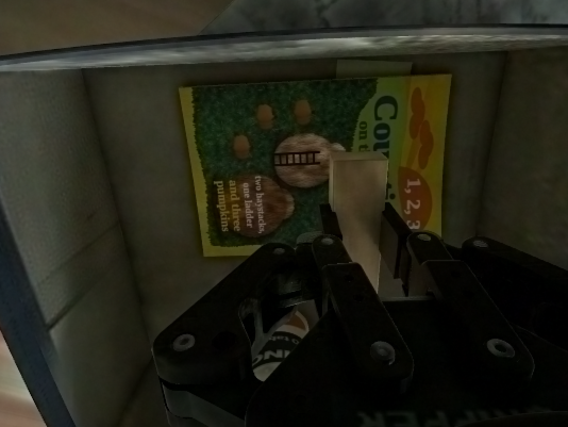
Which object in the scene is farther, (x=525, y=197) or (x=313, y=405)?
(x=525, y=197)

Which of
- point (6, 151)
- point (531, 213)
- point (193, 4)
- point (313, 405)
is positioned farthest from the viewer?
point (193, 4)

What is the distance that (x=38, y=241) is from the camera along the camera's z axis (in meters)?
0.199

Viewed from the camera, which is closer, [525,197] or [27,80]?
[27,80]

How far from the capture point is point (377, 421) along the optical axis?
0.210 ft

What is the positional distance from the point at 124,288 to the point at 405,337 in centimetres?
26.4

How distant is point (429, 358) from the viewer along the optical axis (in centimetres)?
7.7

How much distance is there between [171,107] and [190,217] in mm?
88

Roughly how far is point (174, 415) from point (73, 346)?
18.6 cm

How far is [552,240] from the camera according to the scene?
198mm

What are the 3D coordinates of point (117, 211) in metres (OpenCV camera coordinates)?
(-0.135, -0.002, 0.274)

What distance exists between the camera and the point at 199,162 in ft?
0.816

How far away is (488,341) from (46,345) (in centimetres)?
23.6

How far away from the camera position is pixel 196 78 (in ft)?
0.761

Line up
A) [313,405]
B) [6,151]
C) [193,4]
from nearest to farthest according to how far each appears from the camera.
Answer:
[313,405] < [6,151] < [193,4]

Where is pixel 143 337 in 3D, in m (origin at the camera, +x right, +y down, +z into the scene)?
(-0.130, 0.114, 0.317)

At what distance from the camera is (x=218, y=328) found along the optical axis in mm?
85

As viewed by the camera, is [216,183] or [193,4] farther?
[193,4]

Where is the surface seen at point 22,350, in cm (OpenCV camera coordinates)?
(-14.4, 7.6, 19.1)

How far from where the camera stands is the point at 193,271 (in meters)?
0.297

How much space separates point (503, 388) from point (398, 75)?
21.1 centimetres

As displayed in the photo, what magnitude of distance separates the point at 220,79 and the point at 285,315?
0.584 feet

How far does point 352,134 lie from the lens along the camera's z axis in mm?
238
